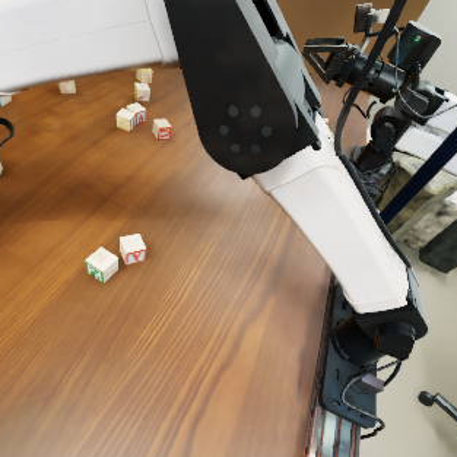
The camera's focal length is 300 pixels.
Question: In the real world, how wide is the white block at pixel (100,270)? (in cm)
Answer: 3.8 cm

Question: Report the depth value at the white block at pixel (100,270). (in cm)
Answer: 40.1 cm

